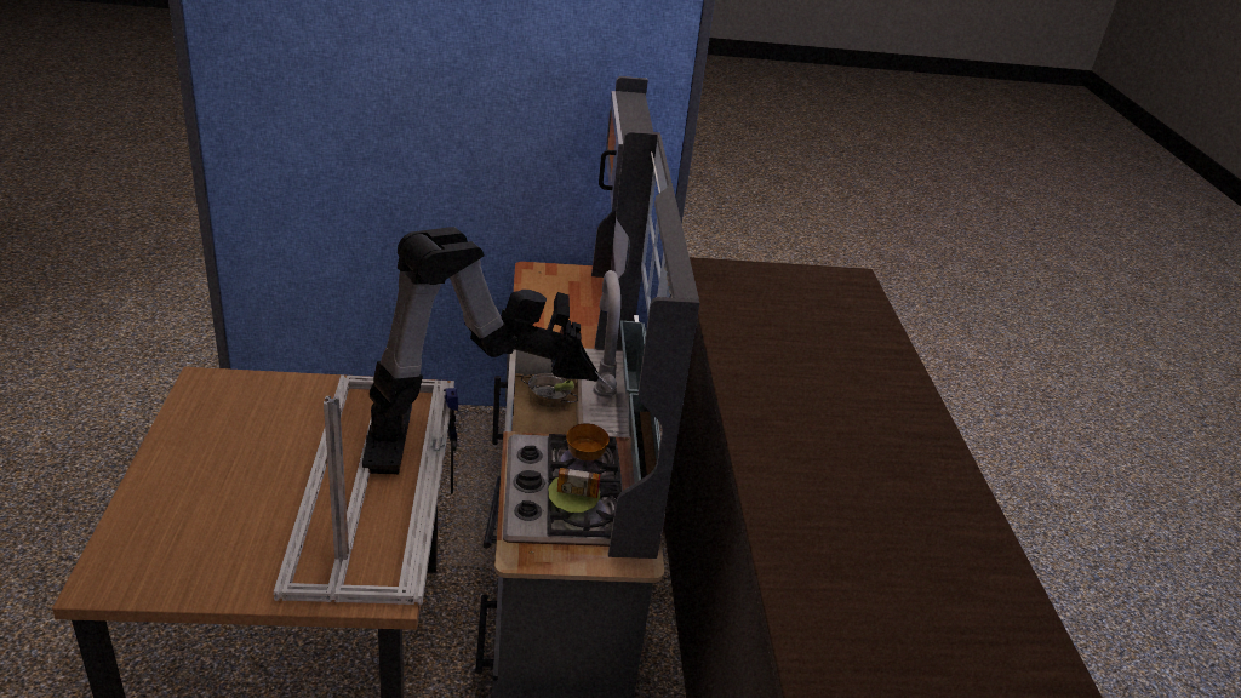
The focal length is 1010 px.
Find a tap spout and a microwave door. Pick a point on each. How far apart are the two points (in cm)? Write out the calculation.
Tap spout: pixel (612, 292), depth ~ 206.5 cm
Microwave door: pixel (611, 153), depth ~ 210.8 cm
Difference across the image ~ 29.3 cm
Depth difference = 210.8 - 206.5 = 4.3 cm
Distance = sqrt(difference across the image**2 + depth difference**2) = sqrt(29.3**2 + 4.3**2) = 29.6 cm
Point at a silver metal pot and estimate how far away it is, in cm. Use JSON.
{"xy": [543, 382], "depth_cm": 233.6}
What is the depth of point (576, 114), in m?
2.452
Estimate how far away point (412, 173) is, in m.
2.514
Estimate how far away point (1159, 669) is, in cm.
238.3
